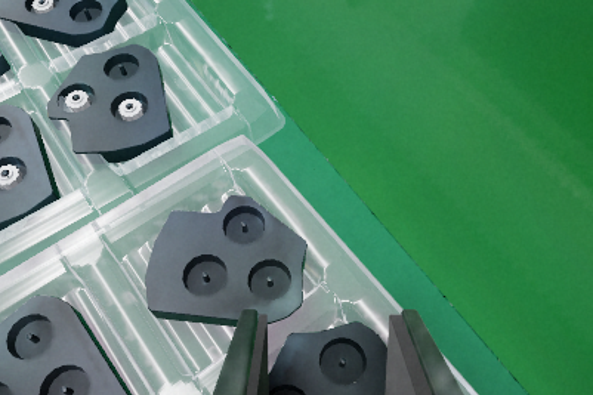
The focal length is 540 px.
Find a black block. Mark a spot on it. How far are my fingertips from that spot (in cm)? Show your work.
Where the fingertips would meet: pixel (328, 362), depth ≈ 14.0 cm
Black block: pixel (225, 283), depth ≈ 16.1 cm
Ahead = object depth - fingertip depth = 16.1 - 14.0 = 2.1 cm
Right of the fingertips ≈ -2.9 cm
Down from the fingertips ≈ -1.8 cm
Straight-line distance = √(ahead² + right² + down²) = √(2.1² + (-2.9)² + (-1.8)²) = 4.0 cm
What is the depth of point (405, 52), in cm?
22.1
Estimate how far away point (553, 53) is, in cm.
22.0
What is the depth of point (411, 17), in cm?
23.1
